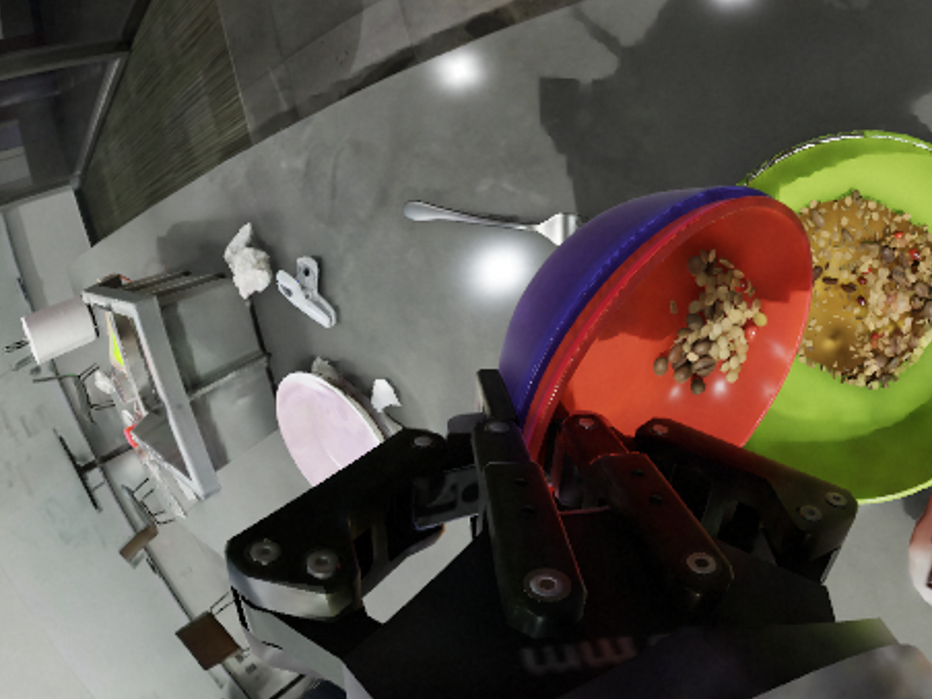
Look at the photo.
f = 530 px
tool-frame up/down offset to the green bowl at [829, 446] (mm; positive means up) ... -65
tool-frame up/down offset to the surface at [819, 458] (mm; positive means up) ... -69
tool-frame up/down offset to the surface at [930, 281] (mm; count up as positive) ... +40
